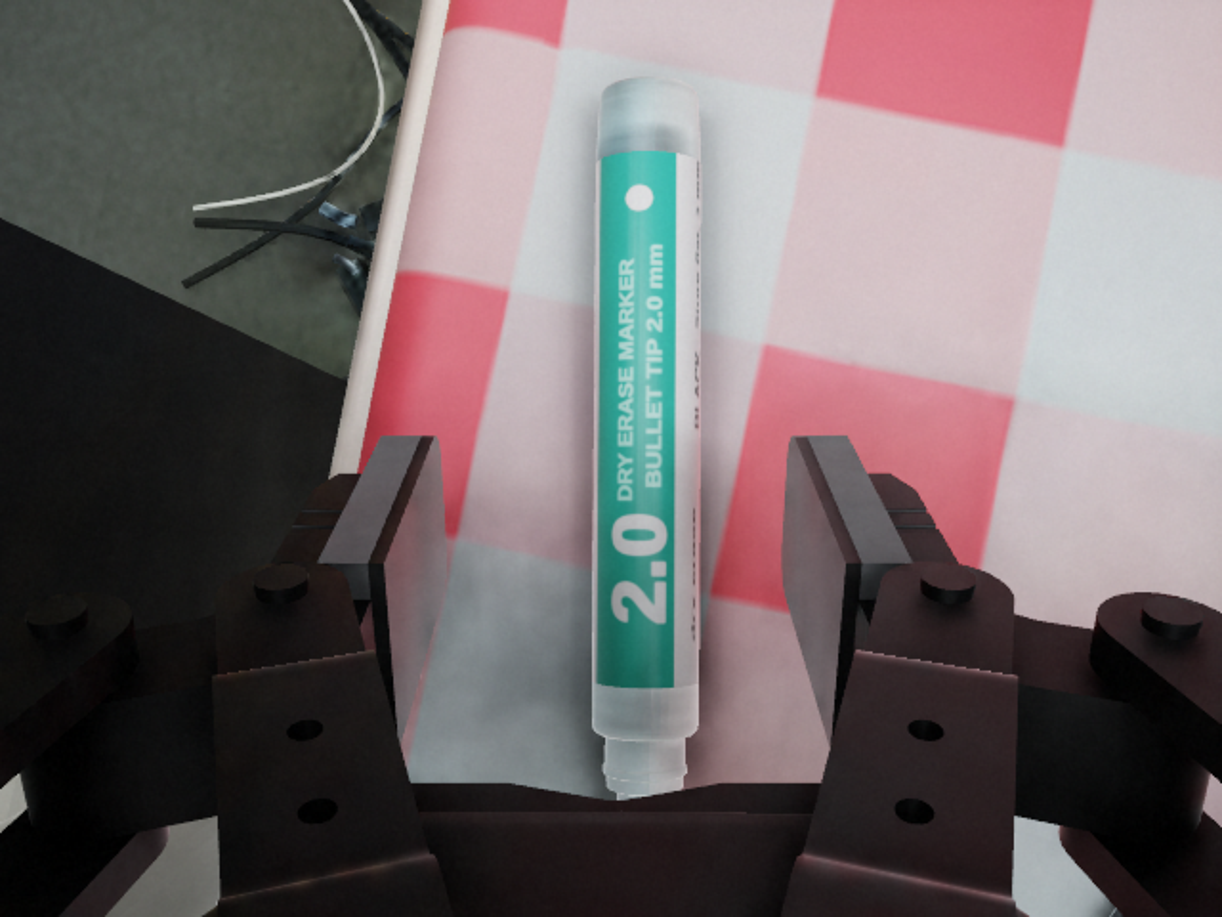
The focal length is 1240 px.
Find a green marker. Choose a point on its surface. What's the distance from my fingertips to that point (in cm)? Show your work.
Where the fingertips would meet: at (613, 520), depth ≈ 15.5 cm
Green marker: at (625, 564), depth ≈ 18.3 cm
Ahead = object depth - fingertip depth = 18.3 - 15.5 = 2.8 cm
Right of the fingertips ≈ 0.2 cm
Down from the fingertips ≈ 0.8 cm
Distance = √(ahead² + right² + down²) = √(2.8² + 0.2² + 0.8²) = 2.9 cm
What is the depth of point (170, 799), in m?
0.112
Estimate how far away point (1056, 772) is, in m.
0.111
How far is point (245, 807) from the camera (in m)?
0.078
